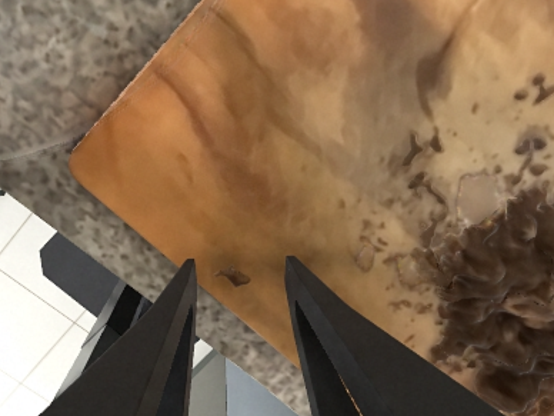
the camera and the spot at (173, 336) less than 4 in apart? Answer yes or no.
yes

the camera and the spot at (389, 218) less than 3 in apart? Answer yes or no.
no

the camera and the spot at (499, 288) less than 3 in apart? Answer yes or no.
no

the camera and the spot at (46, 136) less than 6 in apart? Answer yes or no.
yes

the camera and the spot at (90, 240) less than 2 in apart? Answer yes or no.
no

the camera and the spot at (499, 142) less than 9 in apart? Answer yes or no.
yes

